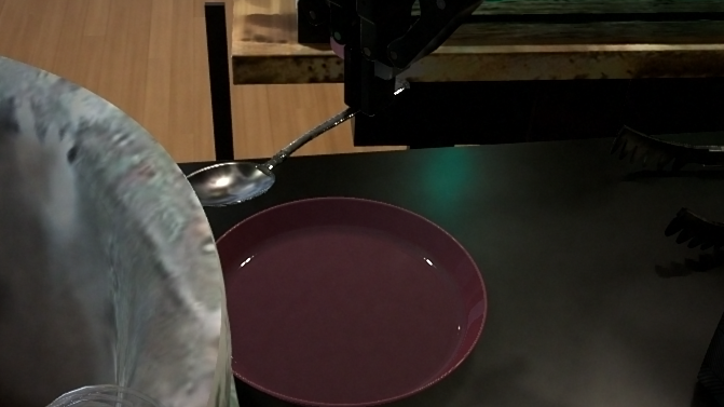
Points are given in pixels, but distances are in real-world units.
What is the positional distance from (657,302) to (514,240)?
106 millimetres

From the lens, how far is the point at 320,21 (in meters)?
0.483

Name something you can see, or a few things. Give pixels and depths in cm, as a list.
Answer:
- silver spoon (210, 186): 45.7 cm

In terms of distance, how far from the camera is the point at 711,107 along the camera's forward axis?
0.848 metres

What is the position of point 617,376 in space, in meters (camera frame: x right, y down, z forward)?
(0.157, 0.106, 0.563)

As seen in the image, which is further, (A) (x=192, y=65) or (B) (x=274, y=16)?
(A) (x=192, y=65)

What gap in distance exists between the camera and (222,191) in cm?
45.7

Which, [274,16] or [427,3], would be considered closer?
[427,3]

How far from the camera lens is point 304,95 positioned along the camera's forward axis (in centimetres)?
216.1

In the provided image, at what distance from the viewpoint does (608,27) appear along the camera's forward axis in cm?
78.5

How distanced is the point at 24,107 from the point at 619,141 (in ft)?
1.732

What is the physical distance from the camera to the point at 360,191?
0.696 meters

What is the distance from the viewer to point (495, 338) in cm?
58.3

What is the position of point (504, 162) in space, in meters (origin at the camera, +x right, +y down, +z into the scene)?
(0.114, -0.033, 0.733)

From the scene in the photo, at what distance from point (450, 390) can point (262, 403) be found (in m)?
0.112

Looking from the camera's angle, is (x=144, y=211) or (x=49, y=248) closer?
(x=144, y=211)

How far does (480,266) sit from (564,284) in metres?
0.058

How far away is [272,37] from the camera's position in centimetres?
77.0
